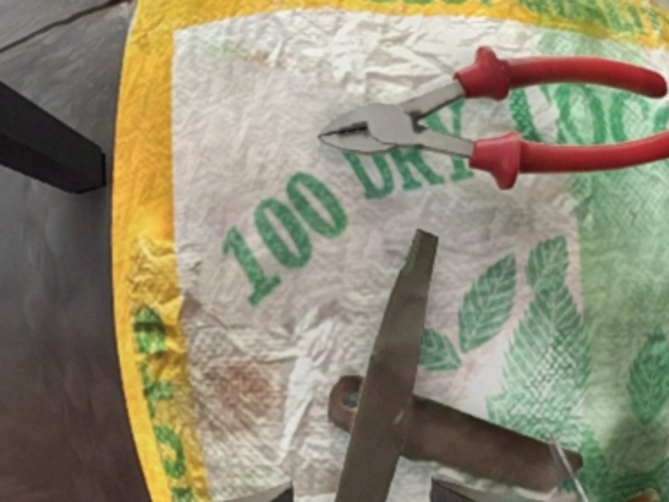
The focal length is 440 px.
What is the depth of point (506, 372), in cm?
20.4
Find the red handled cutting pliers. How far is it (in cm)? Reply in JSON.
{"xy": [509, 155], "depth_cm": 17.4}
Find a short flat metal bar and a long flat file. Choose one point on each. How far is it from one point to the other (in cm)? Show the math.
Short flat metal bar: pixel (433, 425), depth ≈ 19.7 cm
Long flat file: pixel (374, 472), depth ≈ 19.2 cm
Offset in the image plane ≈ 3.5 cm
Depth offset = 19.7 - 19.2 = 0.5 cm
Distance = √(offset in the image plane² + depth offset²) = √(3.5² + 0.5²) = 3.5 cm
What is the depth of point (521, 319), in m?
0.203
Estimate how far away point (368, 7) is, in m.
0.187
